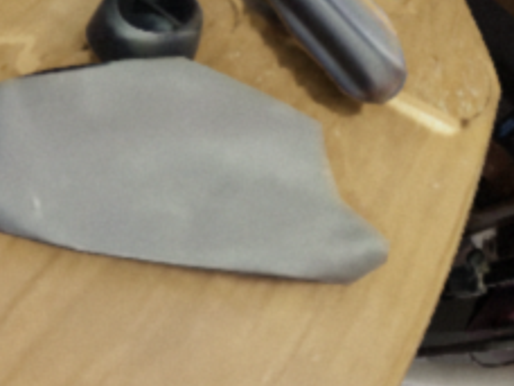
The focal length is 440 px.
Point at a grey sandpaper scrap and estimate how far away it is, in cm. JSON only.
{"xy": [149, 172], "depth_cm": 7.9}
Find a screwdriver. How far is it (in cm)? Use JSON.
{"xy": [357, 28], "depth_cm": 8.4}
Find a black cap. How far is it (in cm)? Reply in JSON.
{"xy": [152, 1], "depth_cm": 9.0}
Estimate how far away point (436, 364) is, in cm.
74.4
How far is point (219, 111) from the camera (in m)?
0.086
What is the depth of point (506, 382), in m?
0.552
